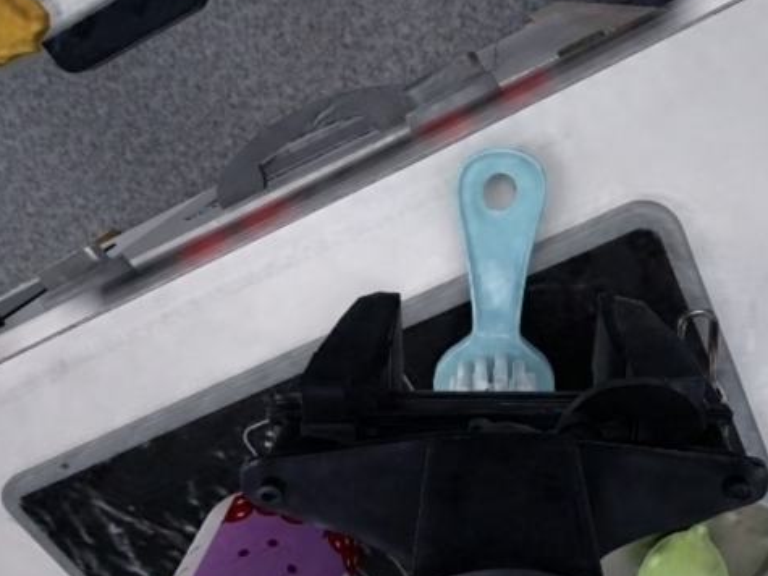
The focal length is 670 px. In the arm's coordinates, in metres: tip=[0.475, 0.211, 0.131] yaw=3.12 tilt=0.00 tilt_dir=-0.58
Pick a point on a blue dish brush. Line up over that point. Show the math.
Blue dish brush: pixel (492, 351)
Where the gripper would land: (495, 284)
Offset right in the image ≈ -0.001 m
Offset up in the image ≈ -0.020 m
Image right, in the arm's axes = (cos(yaw), sin(yaw)) = (cos(3.12), sin(3.12)) = (-1.000, 0.022)
Image up, in the arm's axes = (-sin(yaw), cos(yaw)) = (-0.022, -1.000)
Move = offset right × image right + offset up × image up = -0.001 × (-1.000, 0.022) + (-0.020) × (-0.022, -1.000) = (0.001, 0.020) m
Target = tip + move = (0.475, 0.211) + (0.001, 0.020) = (0.476, 0.231) m
Length of the move = √(0.001² + 0.020²) = 0.02002 m
Lined up already (within 0.02 m)? 0.02002 ≥ 0.02, so no
